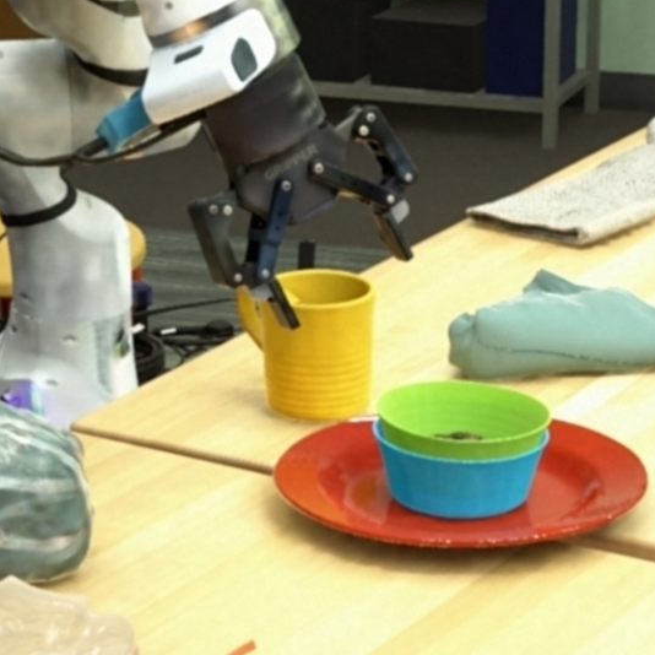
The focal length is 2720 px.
1. Kindly provide the distance between the green bowl located at [404, 420] and the teal towel located at [640, 336]. Use meters.
0.32 m.
2. Work out how far the point at [108, 145] is from the point at [112, 279]. Use meters.
0.67 m.
3. Give me the range from the camera to the point at [610, 153]. Use meters.
2.81 m.
4. Is the green bowl located at [404, 420] set back farther from the camera than the point at [112, 279]?
No.
